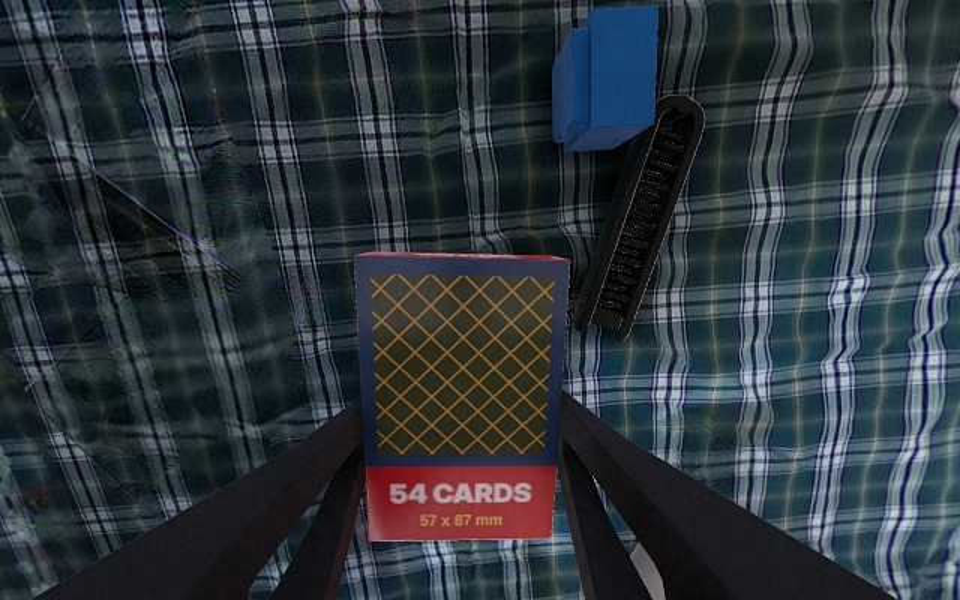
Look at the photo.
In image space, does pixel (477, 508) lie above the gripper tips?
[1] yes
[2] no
2
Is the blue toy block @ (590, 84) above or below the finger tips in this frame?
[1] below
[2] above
2
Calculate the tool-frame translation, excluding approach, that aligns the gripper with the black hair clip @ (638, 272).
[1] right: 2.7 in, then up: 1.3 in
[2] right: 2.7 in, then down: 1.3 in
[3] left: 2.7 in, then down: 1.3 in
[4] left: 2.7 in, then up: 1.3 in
1
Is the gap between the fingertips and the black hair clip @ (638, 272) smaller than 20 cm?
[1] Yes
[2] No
1
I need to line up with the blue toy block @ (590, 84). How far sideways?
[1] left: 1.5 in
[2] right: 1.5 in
2
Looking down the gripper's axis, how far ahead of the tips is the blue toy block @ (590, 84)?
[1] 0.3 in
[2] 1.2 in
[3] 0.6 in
2
